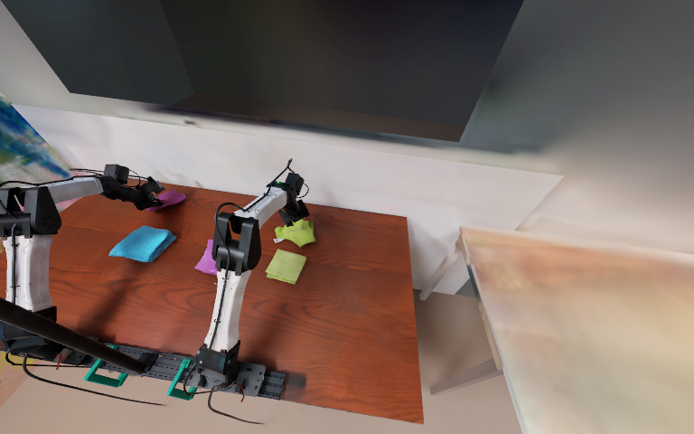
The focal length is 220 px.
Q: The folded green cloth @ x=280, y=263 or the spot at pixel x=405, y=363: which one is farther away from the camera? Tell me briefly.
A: the folded green cloth @ x=280, y=263
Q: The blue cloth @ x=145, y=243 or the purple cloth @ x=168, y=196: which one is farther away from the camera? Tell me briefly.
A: the purple cloth
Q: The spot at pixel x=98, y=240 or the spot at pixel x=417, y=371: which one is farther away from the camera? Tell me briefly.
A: the spot at pixel x=98, y=240
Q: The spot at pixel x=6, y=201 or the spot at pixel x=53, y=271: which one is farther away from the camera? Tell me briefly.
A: the spot at pixel x=53, y=271
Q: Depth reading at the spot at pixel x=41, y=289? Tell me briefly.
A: About 0.588 m from the camera.
